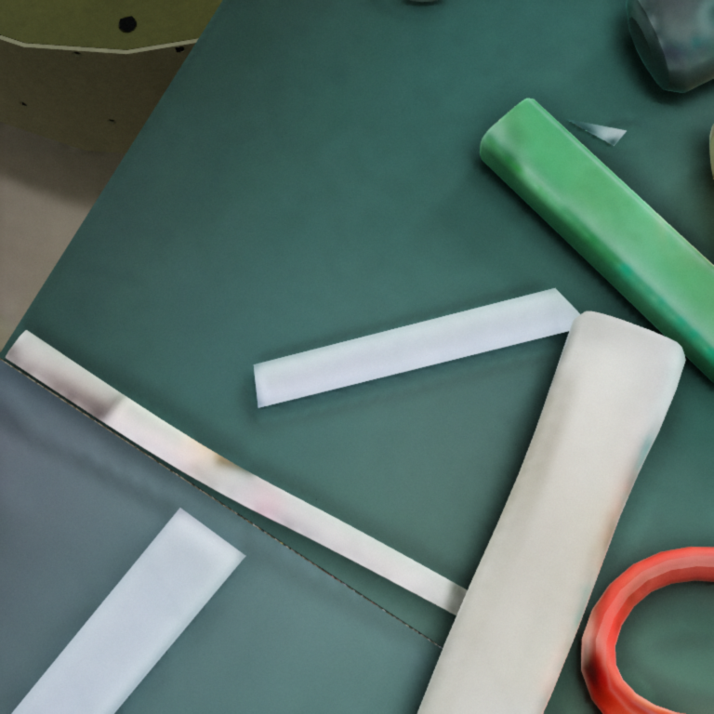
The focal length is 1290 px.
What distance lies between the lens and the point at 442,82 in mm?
407

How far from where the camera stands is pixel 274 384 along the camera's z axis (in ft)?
1.24

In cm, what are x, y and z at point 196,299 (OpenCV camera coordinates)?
(-4.9, -1.7, 39.1)

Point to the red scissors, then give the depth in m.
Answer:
(661,571), 0.349 m

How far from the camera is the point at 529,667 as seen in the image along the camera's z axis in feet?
1.09

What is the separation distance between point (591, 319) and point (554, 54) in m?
0.10

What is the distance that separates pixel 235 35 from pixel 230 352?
0.11 m

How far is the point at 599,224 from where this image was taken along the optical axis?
37.3 centimetres

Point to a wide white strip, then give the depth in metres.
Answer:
[89, 680], 0.357 metres

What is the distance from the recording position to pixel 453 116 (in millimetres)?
404

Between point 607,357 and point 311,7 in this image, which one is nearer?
point 607,357

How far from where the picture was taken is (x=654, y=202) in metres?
0.39

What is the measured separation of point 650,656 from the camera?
35.4 cm

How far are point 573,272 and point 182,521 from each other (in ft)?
0.45

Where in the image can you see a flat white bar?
(642, 368)

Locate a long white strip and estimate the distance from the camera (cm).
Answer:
(270, 382), 37.9 cm

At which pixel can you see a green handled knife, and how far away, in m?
(648, 257), 0.369 m

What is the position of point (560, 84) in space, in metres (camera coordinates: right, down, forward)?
(0.064, -0.086, 0.405)

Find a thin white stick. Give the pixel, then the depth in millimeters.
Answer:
[173, 440], 375 millimeters

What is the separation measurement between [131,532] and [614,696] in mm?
142

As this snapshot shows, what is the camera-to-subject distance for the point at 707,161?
1.296ft
